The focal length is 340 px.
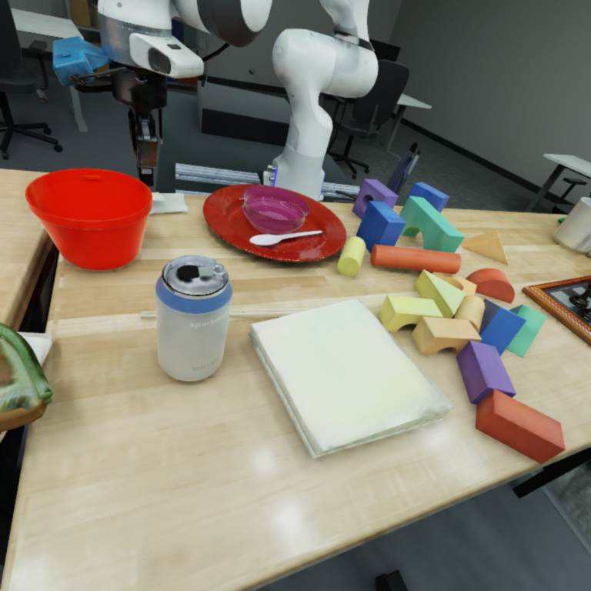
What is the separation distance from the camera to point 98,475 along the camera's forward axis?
0.27 m

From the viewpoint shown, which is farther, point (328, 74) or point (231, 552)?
point (328, 74)

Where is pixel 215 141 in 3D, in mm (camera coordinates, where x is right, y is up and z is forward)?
(-303, 582, 1275)

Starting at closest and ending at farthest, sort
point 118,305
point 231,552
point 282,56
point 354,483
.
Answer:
1. point 231,552
2. point 354,483
3. point 118,305
4. point 282,56

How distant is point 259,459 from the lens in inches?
12.08

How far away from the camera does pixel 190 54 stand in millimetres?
462

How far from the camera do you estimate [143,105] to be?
48.3 centimetres

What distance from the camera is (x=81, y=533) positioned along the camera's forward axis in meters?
0.24

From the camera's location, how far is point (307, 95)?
77.8cm

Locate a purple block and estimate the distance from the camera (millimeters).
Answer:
[485,375], 402 millimeters

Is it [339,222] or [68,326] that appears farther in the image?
[339,222]

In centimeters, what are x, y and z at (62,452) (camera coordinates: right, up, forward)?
(-18.9, -12.7, 27.5)

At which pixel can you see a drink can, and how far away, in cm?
(204, 308), 27.9 cm

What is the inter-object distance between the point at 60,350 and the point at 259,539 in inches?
10.28

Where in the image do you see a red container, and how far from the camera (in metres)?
(108, 228), 0.379 metres

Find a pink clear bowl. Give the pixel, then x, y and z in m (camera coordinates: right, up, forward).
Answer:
(265, 208), at (-0.056, 0.165, 0.643)

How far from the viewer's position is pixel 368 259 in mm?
614

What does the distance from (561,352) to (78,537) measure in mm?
655

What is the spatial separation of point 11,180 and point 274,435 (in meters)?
0.58

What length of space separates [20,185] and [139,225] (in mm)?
286

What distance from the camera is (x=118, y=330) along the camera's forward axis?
37.5 cm
